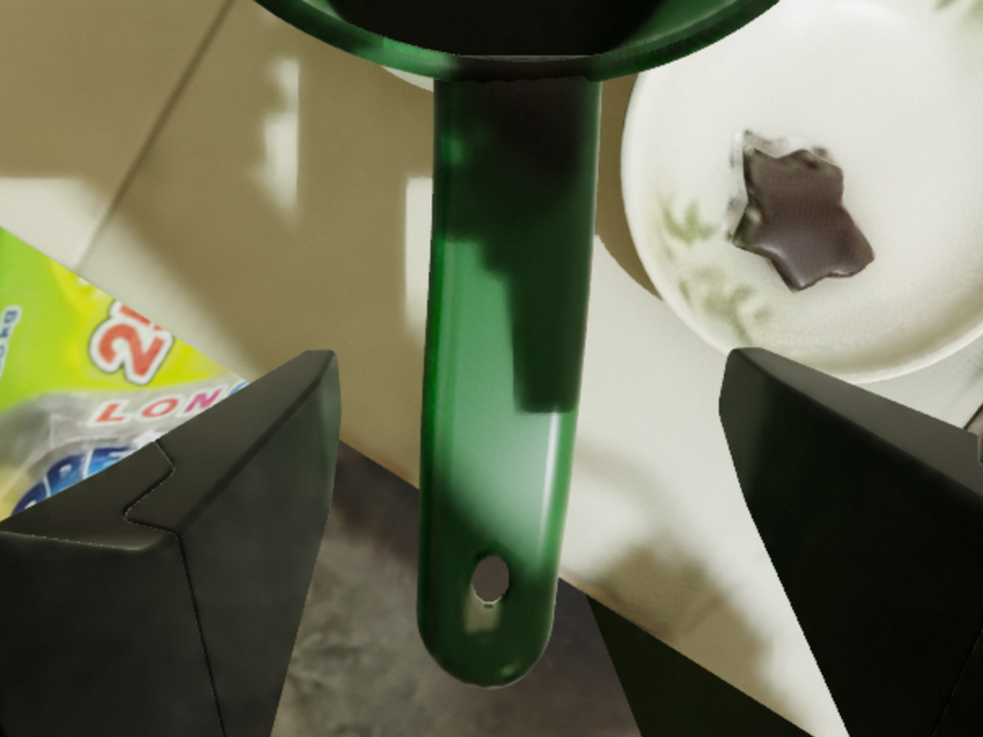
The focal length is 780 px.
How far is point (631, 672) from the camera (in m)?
0.698
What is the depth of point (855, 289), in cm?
22.7
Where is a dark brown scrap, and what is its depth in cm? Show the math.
Pixel: (812, 206)
Edge pixels: (765, 151), (817, 283)
Span in pixels = sqrt((817 - 765)**2 + (283 - 151)**2) = 142 px
Real span ~ 4.0 cm
Distance from the camera = focal length * real span / span in pixels = 780 * 4.0 / 142 = 22.0 cm
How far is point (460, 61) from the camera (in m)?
0.127
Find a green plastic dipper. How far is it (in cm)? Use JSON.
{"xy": [498, 450], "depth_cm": 14.0}
